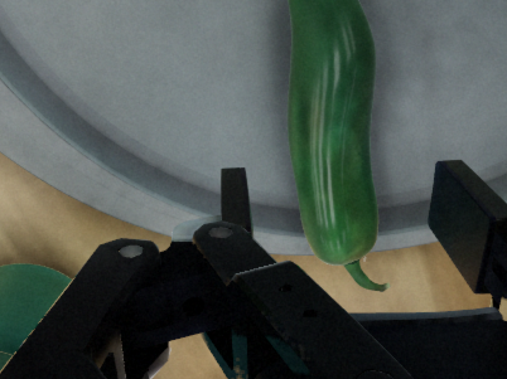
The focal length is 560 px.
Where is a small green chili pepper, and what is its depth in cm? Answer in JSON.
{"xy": [328, 59], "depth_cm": 17.7}
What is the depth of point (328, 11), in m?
0.172
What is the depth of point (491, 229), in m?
0.127
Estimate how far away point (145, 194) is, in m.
0.218
